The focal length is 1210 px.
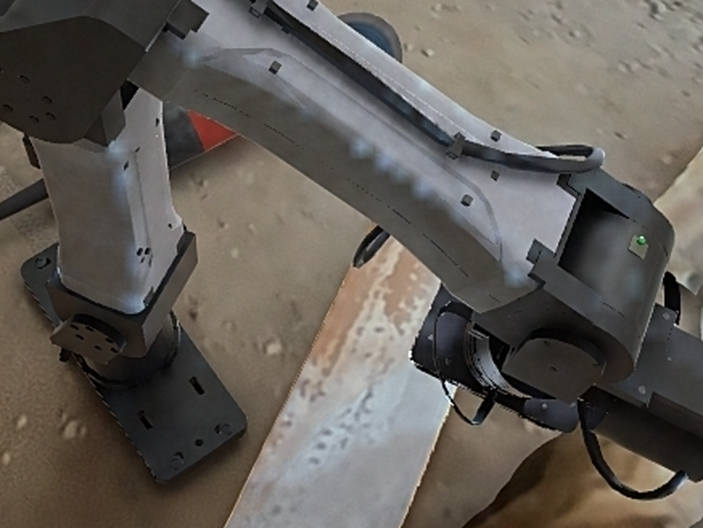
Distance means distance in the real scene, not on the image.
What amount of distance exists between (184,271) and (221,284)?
144 mm

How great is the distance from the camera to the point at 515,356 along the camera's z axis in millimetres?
528

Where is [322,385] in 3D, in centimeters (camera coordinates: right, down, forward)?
(-1.9, 8.3, 83.8)

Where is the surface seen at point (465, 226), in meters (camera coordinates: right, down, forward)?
(0.046, -0.015, 0.479)

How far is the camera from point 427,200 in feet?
1.566

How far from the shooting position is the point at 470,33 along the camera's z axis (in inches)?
39.03

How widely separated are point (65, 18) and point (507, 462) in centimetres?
48.8

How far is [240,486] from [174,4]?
0.447m

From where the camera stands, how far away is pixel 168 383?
2.740ft

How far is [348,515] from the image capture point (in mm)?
795

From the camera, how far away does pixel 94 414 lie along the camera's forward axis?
84.3 centimetres

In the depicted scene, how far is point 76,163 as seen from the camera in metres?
0.581

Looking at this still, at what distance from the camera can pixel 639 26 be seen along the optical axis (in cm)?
99.0

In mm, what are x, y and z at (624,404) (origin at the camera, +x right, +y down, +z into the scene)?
(129, 66, 568)

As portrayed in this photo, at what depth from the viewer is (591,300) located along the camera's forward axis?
19.28 inches

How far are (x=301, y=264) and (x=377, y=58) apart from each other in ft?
1.398

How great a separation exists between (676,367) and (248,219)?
16.97 inches
